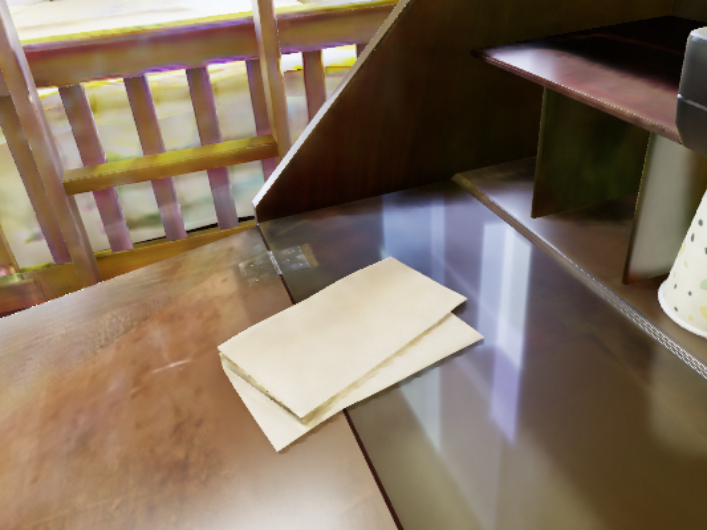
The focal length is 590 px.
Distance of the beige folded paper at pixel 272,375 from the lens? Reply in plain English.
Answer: The depth is 39.7 cm.
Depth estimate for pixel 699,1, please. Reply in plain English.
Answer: Estimated at 61.5 cm.
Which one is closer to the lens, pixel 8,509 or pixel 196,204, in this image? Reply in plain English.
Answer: Pixel 8,509 is closer.
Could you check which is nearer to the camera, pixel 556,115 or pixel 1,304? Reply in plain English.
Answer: Going with pixel 556,115.
